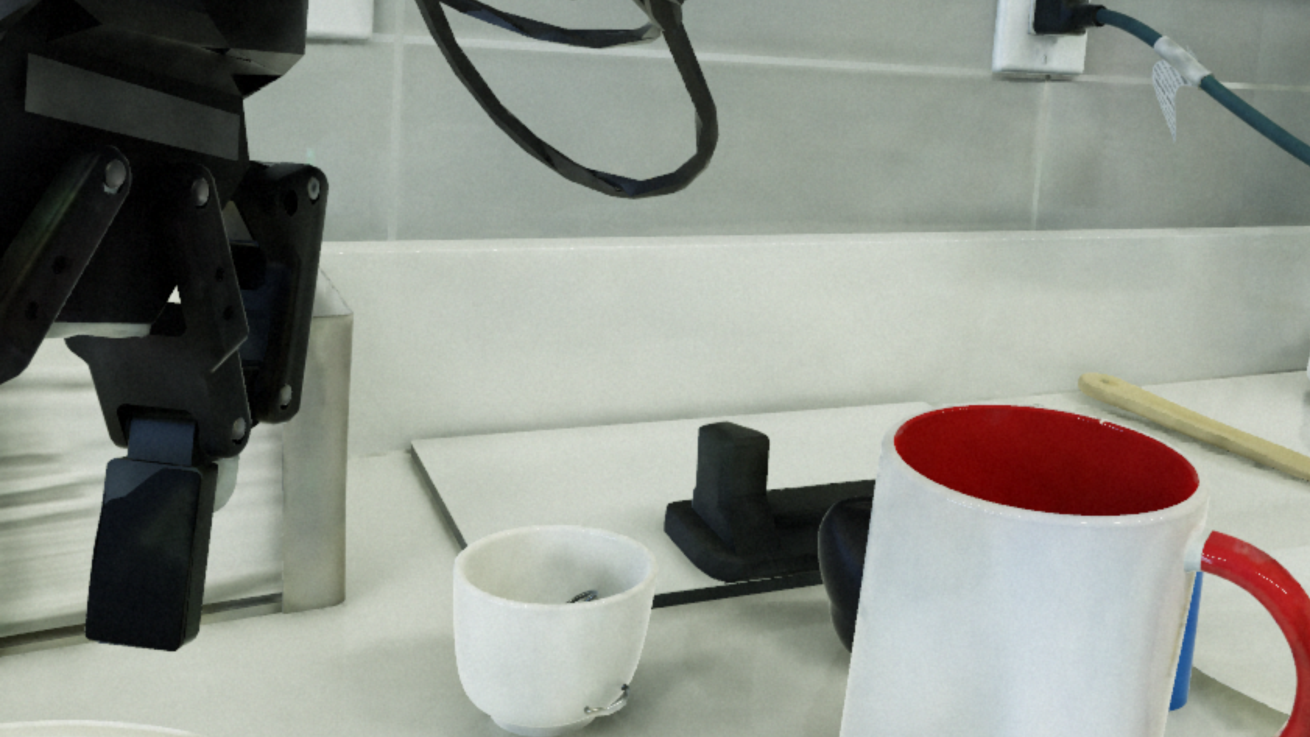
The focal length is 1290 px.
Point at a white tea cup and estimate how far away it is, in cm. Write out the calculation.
Position in the image: (502, 667)
Endpoints: (555, 525), (555, 735)
Size in the image = 735 − 525 = 210 px
Physical size ≈ 6.8 cm
Distance from the camera = focal length × physical size / size in the image = 1290 × 6.8 / 210 = 41.8 cm
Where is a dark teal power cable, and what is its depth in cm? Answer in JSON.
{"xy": [1187, 66], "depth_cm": 70.2}
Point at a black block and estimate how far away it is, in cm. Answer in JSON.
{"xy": [731, 477], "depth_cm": 52.3}
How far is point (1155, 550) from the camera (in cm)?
32.9
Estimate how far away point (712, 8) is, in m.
0.704
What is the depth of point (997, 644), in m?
0.326
